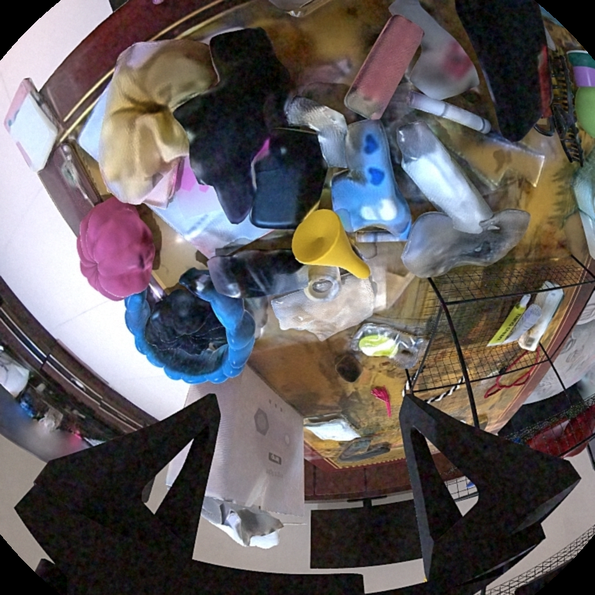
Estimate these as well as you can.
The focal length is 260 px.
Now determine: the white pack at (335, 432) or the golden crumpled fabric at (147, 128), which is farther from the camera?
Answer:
The white pack.
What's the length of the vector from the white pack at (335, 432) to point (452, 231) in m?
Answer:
~0.488 m.
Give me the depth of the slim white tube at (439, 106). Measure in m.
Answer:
~0.142 m.
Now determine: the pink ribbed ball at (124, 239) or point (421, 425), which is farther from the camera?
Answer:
The pink ribbed ball at (124, 239).
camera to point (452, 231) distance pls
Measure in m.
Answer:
~0.200 m.
